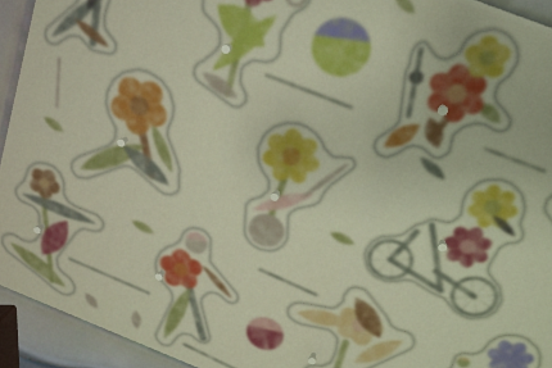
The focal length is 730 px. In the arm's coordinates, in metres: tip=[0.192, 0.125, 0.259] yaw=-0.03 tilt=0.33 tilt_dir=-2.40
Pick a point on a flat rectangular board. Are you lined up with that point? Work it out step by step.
Flat rectangular board: pixel (544, 271)
Going straight down, the gripper lands at: (378, 57)
Gap right in the picture ≈ 0.083 m
Gap up in the picture ≈ -0.096 m
Picture right, in the arm's axes = (cos(yaw), sin(yaw)) = (cos(-0.03), sin(-0.03)) = (1.000, -0.030)
Picture up, in the arm's axes = (-sin(yaw), cos(yaw)) = (0.030, 1.000)
Move = gap right × picture right + gap up × picture up = 0.083 × (1.000, -0.030) + (-0.096) × (0.030, 1.000) = (0.080, -0.098) m
Target = tip + move = (0.192, 0.125) + (0.080, -0.098) = (0.272, 0.027) m
Distance to move = √(0.080² + (-0.098)²) = 0.127 m
Lined up (within 0.02 m)? 0.127 ≥ 0.02, so no
